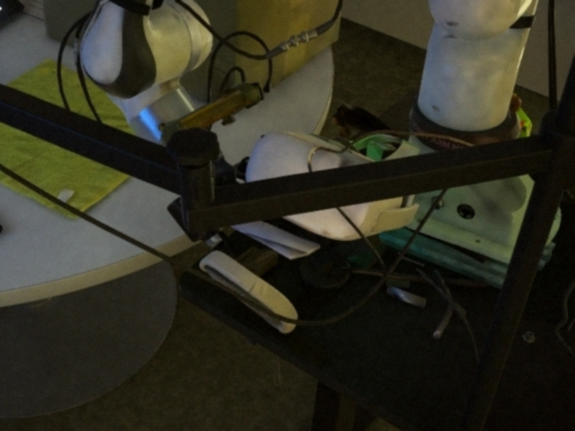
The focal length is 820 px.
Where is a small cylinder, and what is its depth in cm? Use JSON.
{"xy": [407, 295], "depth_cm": 103.1}
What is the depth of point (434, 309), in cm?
102.8
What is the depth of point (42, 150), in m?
1.341
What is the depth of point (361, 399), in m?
0.930
